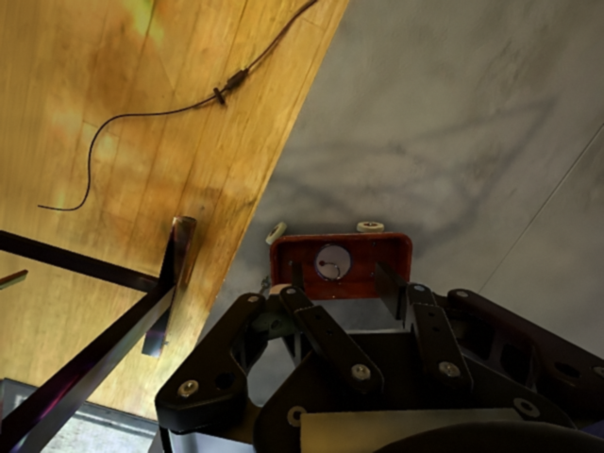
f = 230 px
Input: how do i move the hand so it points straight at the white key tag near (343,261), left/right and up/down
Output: Adjust 0.008m to the right and 0.002m up.
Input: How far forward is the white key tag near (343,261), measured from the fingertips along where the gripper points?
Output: 0.015m.
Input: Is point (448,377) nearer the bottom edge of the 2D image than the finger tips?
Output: Yes.
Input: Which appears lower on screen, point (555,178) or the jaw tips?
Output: In the photo, the jaw tips appear lower than point (555,178).
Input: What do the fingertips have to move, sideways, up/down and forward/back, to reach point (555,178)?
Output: Head 0.190m to the right, 0.064m up and 0.039m forward.
